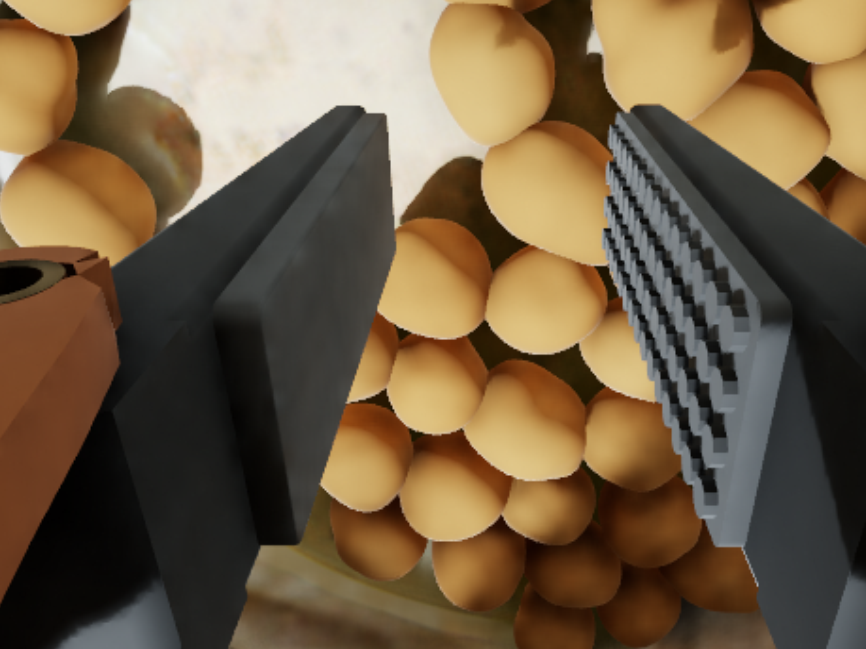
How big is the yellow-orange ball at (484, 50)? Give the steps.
Actual span ≈ 2.6 cm
Edge pixels: (460, 2), (524, 130)
Apparent span = sqrt((524 - 460)^2 + (130 - 2)^2) = 143 px
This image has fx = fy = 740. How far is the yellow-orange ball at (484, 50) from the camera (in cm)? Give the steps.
Depth = focal length * actual span / apparent span = 740 * 2.6 / 143 = 13.5 cm
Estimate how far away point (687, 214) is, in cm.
6.4
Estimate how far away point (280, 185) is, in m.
0.067
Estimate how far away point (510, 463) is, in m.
0.181
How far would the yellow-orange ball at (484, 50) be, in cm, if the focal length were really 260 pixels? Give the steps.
Depth = focal length * actual span / apparent span = 260 * 2.6 / 143 = 4.7 cm
